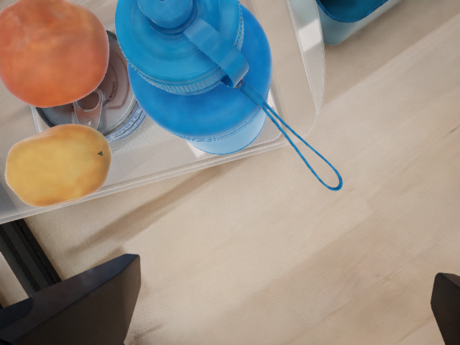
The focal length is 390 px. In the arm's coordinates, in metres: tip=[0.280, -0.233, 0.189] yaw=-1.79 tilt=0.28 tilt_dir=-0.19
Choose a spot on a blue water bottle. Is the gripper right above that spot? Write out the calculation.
Blue water bottle: pixel (225, 123)
Going straight down, the gripper lands at: (266, 218)
Gap right in the image ≈ -0.026 m
Gap up in the image ≈ 0.056 m
Image right, in the arm's axes = (cos(yaw), sin(yaw)) = (cos(-1.79), sin(-1.79)) = (-0.217, -0.976)
Image up, in the arm's axes = (-sin(yaw), cos(yaw)) = (0.976, -0.217)
Move = gap right · image right + gap up · image up = -0.026 · (-0.217, -0.976) + 0.056 · (0.976, -0.217) = (0.060, 0.013) m
Goal = tip + move = (0.280, -0.233) + (0.060, 0.013) = (0.340, -0.220) m
Length of the move = √(0.060² + 0.013²) = 0.061 m
Lined up (within 0.02 m)? 0.061 ≥ 0.02, so no
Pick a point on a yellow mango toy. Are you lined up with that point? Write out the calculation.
Yellow mango toy: pixel (67, 162)
Going straight down, the gripper lands at: (266, 218)
Gap right in the image ≈ -0.130 m
Gap up in the image ≈ 0.036 m
Image right, in the arm's axes = (cos(yaw), sin(yaw)) = (cos(-1.79), sin(-1.79)) = (-0.217, -0.976)
Image up, in the arm's axes = (-sin(yaw), cos(yaw)) = (0.976, -0.217)
Move = gap right · image right + gap up · image up = -0.130 · (-0.217, -0.976) + 0.036 · (0.976, -0.217) = (0.063, 0.119) m
Goal = tip + move = (0.280, -0.233) + (0.063, 0.119) = (0.343, -0.114) m
Length of the move = √(0.063² + 0.119²) = 0.135 m
Lined up (within 0.02 m)? 0.135 ≥ 0.02, so no
